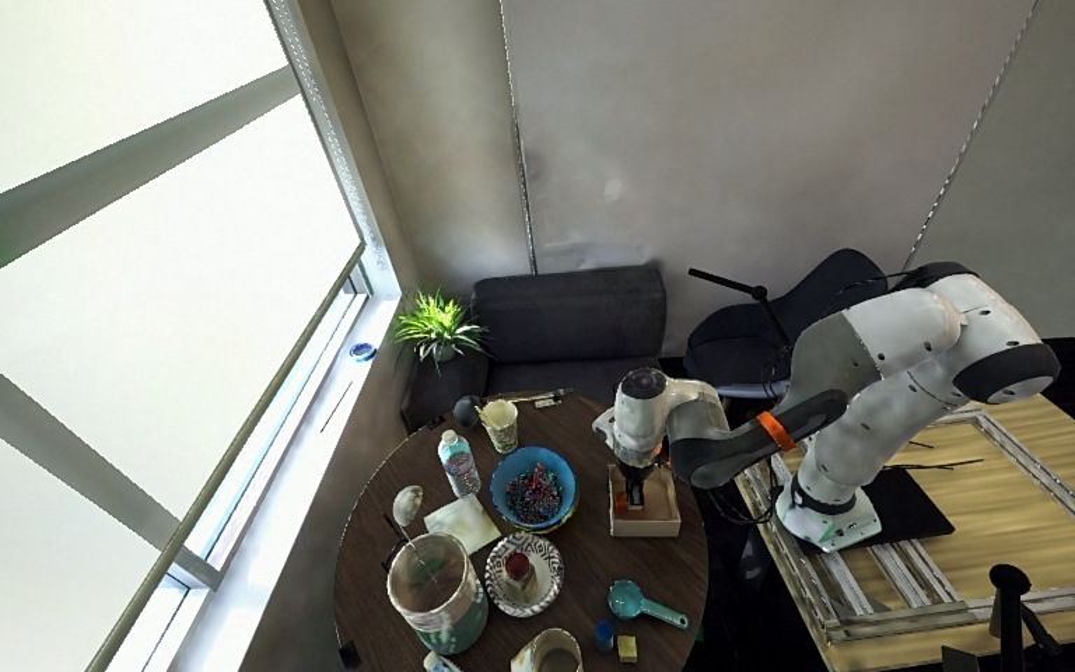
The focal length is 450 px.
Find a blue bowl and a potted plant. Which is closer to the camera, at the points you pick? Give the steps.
Blue bowl: at (559, 468), depth ≈ 98.0 cm
Potted plant: at (448, 331), depth ≈ 188.7 cm
Compare the depths: 98.0 < 188.7
Answer: blue bowl
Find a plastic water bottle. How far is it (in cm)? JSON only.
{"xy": [462, 487], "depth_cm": 98.7}
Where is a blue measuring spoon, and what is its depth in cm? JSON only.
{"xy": [626, 594], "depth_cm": 83.7}
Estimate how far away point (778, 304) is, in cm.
224.1
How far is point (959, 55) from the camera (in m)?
1.597
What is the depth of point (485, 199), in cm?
200.2
